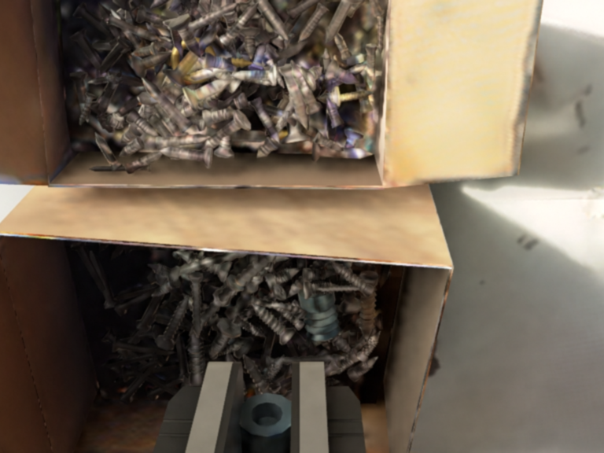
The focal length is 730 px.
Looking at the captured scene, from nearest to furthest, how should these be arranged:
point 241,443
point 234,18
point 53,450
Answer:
point 241,443 → point 234,18 → point 53,450

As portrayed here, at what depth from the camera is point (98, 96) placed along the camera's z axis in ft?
0.64

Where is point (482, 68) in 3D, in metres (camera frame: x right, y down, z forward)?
(0.040, -0.035, 0.159)

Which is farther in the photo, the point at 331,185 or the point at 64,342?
the point at 64,342

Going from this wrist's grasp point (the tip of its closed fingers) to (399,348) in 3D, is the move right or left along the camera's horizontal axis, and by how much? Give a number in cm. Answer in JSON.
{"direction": "right", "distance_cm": 3.8}

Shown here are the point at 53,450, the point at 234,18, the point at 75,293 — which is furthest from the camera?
the point at 75,293

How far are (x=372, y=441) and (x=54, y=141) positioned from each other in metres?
0.13

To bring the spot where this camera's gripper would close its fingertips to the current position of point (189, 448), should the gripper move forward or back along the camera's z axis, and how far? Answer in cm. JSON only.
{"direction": "back", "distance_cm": 2.4}

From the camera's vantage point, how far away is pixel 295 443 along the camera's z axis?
128mm

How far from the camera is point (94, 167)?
189mm

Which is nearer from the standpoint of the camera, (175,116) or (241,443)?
(241,443)

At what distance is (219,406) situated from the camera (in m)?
0.14

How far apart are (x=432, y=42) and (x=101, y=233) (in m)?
0.09

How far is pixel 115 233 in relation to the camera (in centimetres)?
17.2

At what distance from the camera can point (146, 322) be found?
222 millimetres

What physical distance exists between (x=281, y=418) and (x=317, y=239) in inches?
1.72

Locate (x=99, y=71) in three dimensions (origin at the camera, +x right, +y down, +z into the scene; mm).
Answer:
(-52, -40, 187)

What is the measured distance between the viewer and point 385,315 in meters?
0.22

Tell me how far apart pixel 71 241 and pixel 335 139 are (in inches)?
3.30

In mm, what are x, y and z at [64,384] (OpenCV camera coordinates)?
(-69, 46, 213)

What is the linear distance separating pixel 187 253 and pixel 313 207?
0.128 ft

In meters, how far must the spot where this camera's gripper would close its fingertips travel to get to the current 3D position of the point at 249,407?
0.005

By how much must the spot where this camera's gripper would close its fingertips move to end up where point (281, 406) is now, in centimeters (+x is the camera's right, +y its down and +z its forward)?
(0.3, -0.2, 0.3)

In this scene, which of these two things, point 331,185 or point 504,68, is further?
point 331,185

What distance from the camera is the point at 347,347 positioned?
21.5 cm

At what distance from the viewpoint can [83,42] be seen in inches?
7.24

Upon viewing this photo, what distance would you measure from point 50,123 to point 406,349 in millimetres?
116
